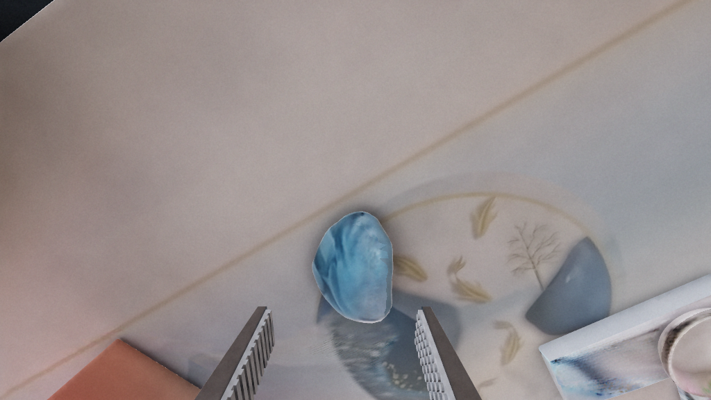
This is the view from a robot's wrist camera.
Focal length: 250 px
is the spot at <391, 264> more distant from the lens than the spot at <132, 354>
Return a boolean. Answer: False
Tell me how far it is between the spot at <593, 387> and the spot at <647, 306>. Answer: Roughly 0.080 meters.
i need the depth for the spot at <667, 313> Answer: Roughly 0.186 meters.
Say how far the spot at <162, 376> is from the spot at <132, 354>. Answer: Roughly 0.030 meters.
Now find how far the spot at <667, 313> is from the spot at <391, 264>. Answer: Roughly 0.221 meters.
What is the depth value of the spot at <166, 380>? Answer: Roughly 0.210 meters.
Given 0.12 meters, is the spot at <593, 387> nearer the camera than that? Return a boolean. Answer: False
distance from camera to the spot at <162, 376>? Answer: Roughly 0.210 meters.
